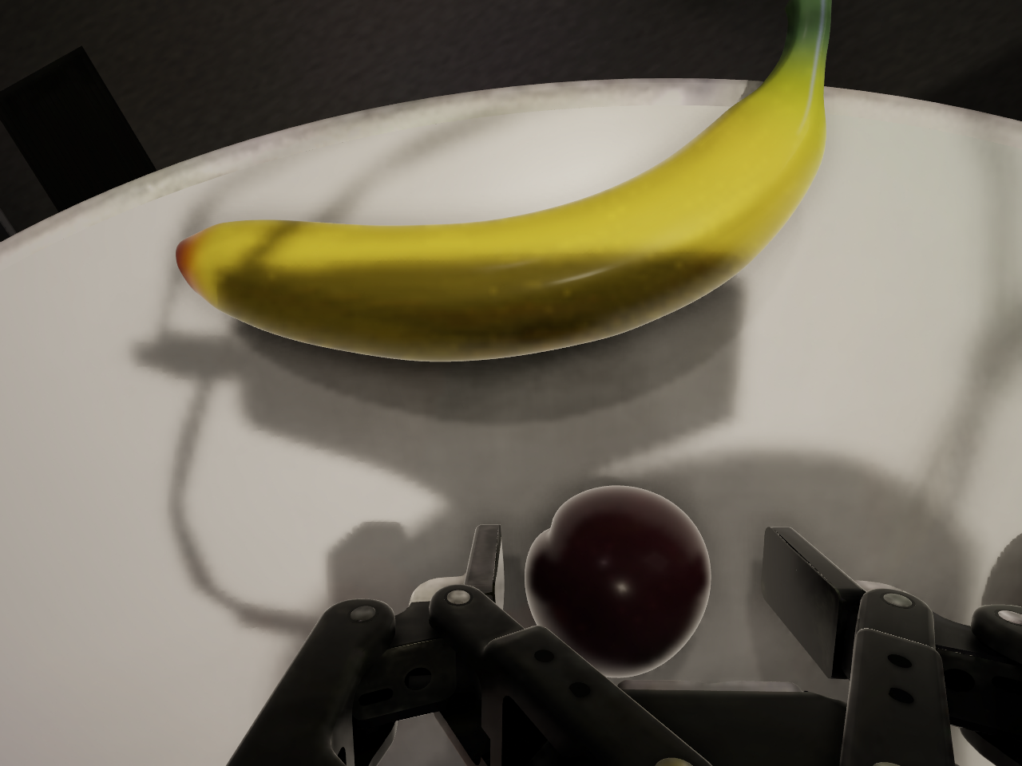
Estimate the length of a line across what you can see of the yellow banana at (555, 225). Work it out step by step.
True size ≈ 14.6 cm
Edges: (276, 334), (825, 120)
Size in pixels = √((825 − 276)² + (334 − 120)²) = 589 px
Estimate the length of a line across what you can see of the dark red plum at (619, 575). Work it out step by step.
True size ≈ 4.3 cm
Edges: (551, 524), (694, 631)
Size in pixels = √((694 − 551)² + (631 − 524)²) = 179 px
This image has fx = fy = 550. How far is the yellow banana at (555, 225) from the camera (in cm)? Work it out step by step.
Depth = focal length × true size / size in pixels = 550 × 14.6 / 589 = 13.6 cm
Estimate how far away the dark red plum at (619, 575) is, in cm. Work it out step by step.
Depth = focal length × true size / size in pixels = 550 × 4.3 / 179 = 13.2 cm
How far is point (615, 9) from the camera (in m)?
1.124
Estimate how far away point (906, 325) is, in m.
0.167
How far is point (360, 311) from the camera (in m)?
0.135
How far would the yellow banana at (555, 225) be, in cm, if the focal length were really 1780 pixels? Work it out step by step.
Depth = focal length × true size / size in pixels = 1780 × 14.6 / 589 = 44.1 cm
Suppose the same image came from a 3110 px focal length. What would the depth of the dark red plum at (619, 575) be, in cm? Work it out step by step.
Depth = focal length × true size / size in pixels = 3110 × 4.3 / 179 = 74.7 cm
